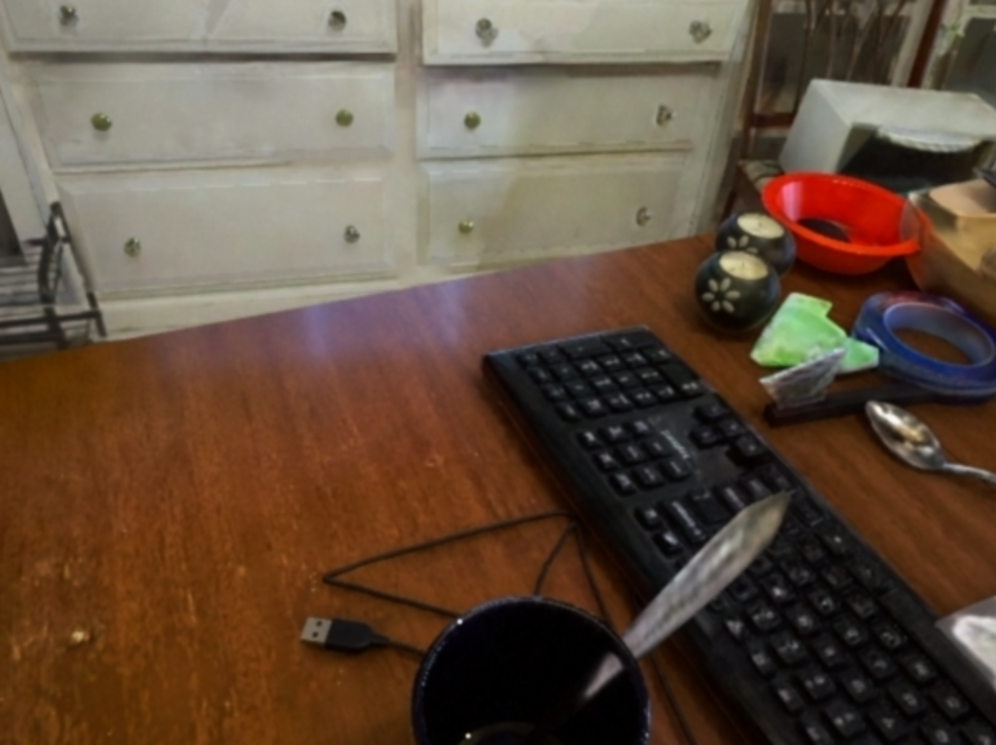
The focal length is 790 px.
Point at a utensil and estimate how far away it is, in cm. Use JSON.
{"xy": [723, 570], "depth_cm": 27.6}
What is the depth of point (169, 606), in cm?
39.0
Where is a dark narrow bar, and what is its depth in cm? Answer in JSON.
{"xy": [806, 389], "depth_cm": 52.8}
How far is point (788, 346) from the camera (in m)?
0.588
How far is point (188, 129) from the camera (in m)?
1.514
